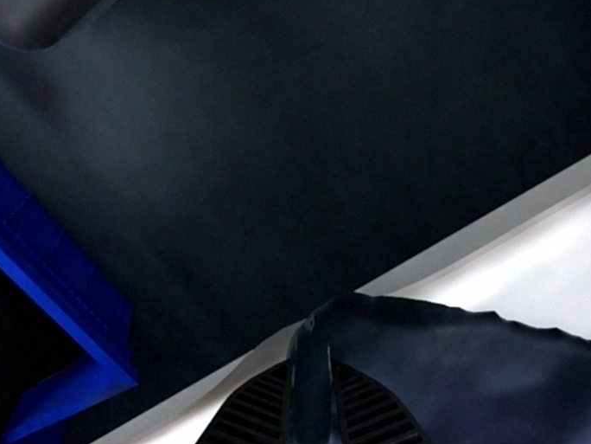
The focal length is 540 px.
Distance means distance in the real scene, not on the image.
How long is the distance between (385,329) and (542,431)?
7.1 cm

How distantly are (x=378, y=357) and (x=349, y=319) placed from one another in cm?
1.5

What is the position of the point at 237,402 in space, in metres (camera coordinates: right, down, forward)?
(-0.013, 0.041, 0.122)

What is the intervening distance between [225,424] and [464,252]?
88mm

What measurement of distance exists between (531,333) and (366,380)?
0.05m

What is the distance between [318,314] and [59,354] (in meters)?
0.83

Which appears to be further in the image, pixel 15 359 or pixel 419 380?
pixel 15 359

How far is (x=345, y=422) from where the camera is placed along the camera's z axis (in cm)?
11.7

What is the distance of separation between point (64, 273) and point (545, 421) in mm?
858

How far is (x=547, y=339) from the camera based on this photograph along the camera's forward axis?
14.5cm

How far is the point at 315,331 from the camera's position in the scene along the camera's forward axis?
0.442 feet

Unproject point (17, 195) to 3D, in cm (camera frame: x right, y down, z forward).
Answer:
(-45.1, -4.2, 88.6)

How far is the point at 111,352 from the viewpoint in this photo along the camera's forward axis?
854 mm

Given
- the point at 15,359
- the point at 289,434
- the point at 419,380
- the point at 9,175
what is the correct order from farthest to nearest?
the point at 9,175, the point at 15,359, the point at 419,380, the point at 289,434

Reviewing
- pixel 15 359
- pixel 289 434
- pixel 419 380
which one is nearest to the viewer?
pixel 289 434

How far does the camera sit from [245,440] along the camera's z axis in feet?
0.38

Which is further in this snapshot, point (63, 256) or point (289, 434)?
point (63, 256)

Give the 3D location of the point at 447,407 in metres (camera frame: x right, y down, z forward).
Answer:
(0.044, 0.054, 0.153)

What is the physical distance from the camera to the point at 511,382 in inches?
6.01

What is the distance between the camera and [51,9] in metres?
0.55

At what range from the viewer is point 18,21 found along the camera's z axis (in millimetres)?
551

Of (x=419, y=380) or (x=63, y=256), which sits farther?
(x=63, y=256)

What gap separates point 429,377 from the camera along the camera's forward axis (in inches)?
5.67
